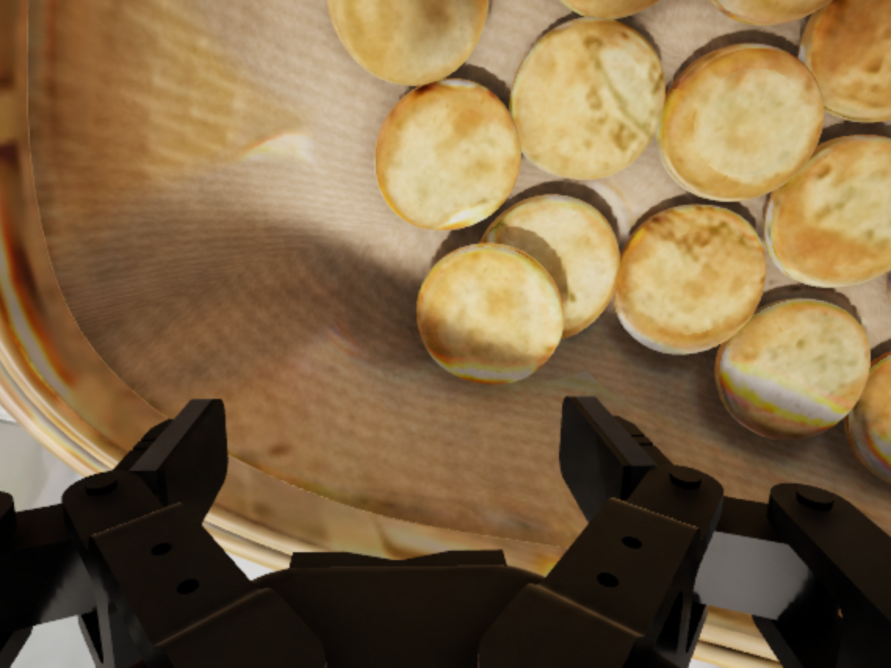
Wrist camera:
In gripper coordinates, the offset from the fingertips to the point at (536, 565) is seven centimetres right, eleven centimetres down and nine centimetres forward.
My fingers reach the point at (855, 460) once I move thirty-four centimetres right, fourteen centimetres down and twenty-three centimetres forward.
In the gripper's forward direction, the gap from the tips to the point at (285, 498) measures nine centimetres.
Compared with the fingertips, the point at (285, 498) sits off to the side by five centimetres left.
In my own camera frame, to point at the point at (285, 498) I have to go down.
